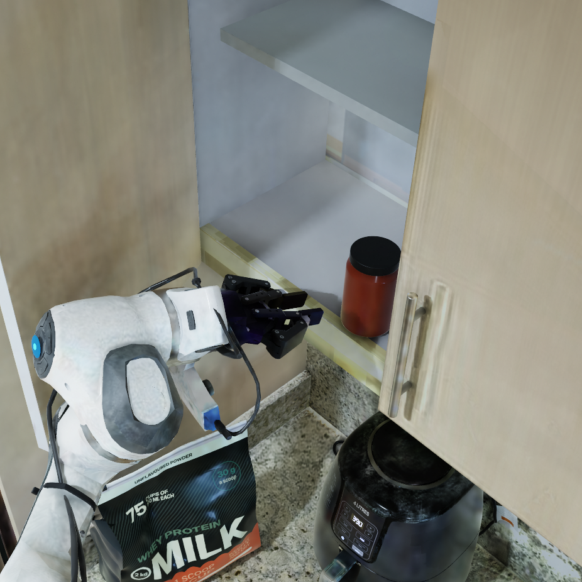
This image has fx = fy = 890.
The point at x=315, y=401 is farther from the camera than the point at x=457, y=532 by 0.464 m.
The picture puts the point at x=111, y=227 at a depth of 1.095 m.
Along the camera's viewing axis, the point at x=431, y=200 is 0.926 m out.
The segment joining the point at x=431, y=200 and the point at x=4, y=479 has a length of 0.830 m.
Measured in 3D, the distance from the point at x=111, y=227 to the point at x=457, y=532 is 0.771 m.
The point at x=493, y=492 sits 1.088 m from the camera.
